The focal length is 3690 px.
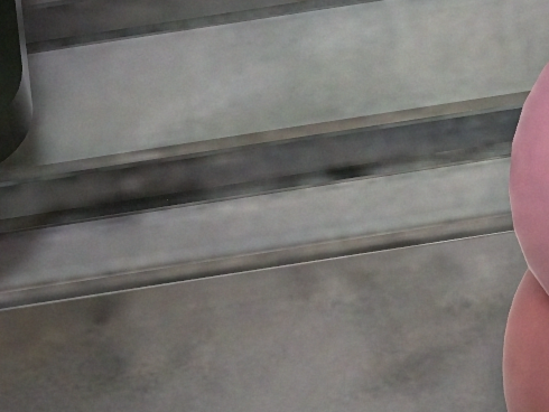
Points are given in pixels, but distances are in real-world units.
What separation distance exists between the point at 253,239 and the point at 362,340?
23 millimetres

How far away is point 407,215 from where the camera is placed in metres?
0.515

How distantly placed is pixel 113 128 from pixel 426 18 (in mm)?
48

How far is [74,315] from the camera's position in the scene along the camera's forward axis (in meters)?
0.511

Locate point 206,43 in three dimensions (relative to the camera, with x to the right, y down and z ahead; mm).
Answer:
(-10, -24, 533)

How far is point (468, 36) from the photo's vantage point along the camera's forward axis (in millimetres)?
530

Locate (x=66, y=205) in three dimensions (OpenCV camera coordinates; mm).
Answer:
(-30, 0, 531)

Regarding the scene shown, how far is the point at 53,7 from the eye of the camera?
0.546m

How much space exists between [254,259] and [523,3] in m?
0.056

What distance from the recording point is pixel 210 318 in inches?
20.05

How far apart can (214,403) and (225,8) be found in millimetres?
72

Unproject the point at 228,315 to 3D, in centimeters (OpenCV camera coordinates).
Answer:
(-0.6, 1.5, 50.9)

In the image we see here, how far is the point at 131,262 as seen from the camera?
515 millimetres

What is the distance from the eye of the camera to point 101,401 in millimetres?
504

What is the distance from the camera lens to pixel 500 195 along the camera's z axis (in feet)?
1.690

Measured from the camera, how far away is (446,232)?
515 millimetres
